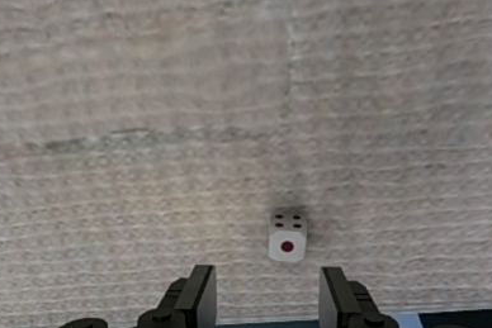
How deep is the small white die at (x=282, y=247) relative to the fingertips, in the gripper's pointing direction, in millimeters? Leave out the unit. 41
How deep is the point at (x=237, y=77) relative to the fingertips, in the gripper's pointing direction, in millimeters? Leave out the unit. 39
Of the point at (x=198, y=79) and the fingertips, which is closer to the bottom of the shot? The fingertips.
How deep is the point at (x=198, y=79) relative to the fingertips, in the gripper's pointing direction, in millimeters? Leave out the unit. 39
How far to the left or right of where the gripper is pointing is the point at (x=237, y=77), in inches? 0.5 to the left
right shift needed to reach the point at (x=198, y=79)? No.
